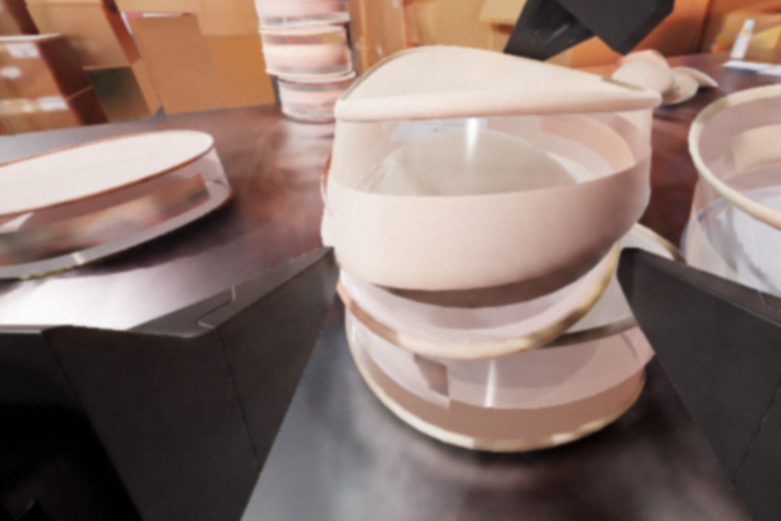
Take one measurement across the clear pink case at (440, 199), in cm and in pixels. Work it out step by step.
Real size ≈ 9.3 cm
Endpoints: (322, 179), (626, 233)
Size in pixels = √((626 − 322)² + (233 − 179)²) = 309 px
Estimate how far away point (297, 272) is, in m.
0.086
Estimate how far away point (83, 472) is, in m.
0.044
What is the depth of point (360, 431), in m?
0.148
